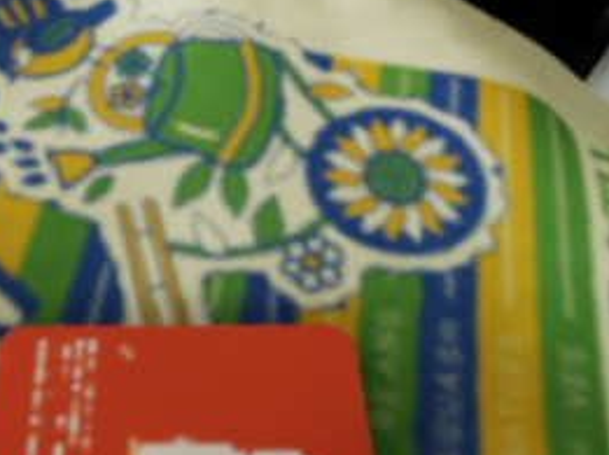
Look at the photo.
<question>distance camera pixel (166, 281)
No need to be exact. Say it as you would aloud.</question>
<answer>Seventeen centimetres.</answer>
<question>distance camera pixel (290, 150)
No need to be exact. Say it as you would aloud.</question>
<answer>Nineteen centimetres.</answer>
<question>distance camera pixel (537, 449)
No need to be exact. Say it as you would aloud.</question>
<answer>Seventeen centimetres.</answer>
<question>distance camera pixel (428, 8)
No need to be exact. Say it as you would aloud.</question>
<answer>Twenty-two centimetres.</answer>
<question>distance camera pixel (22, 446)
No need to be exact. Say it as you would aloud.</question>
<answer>Thirteen centimetres.</answer>
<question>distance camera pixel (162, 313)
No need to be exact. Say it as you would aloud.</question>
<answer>Sixteen centimetres.</answer>
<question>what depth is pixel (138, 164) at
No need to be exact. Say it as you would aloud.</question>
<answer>Eighteen centimetres.</answer>
